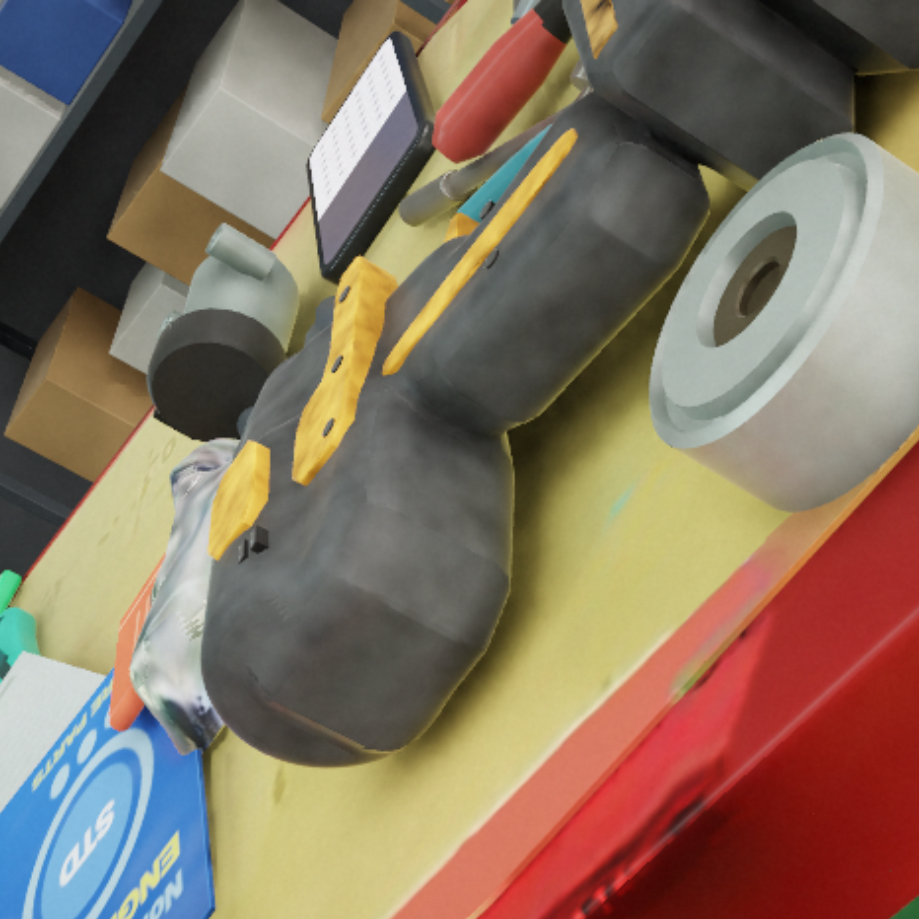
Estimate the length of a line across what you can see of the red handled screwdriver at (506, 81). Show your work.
Real span: about 2.2 cm
Opposite edges: (479, 59), (529, 100)
Span in the image = sqrt((529 - 479)^2 + (100 - 59)^2) = 65 px
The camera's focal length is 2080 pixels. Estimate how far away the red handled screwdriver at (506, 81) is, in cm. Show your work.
Distance from the camera = focal length * real span / span in the image = 2080 * 2.2 / 65 = 70.4 cm
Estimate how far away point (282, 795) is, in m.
0.604
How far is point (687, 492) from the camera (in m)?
0.475
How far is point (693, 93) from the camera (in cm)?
46.8
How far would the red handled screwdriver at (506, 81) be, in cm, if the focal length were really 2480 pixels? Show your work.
Distance from the camera = focal length * real span / span in the image = 2480 * 2.2 / 65 = 83.9 cm
